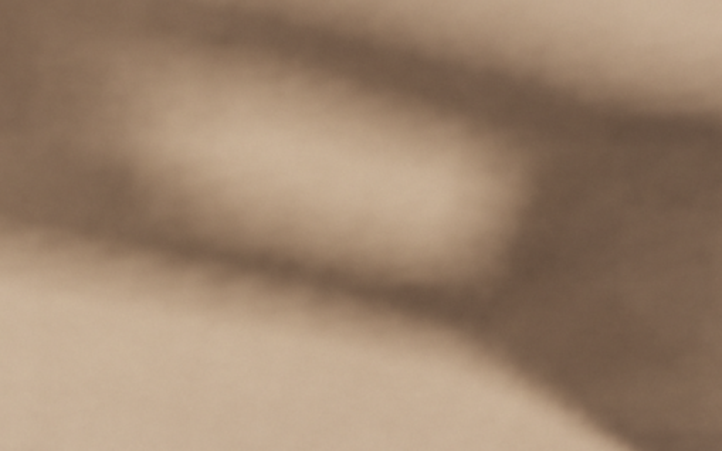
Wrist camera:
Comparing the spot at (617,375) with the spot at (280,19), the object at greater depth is the spot at (617,375).
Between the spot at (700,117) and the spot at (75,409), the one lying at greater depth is the spot at (75,409).
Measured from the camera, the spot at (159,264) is 10 cm away.
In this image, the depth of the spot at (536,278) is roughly 10 cm.
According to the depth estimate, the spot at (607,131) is 9 cm from the camera.
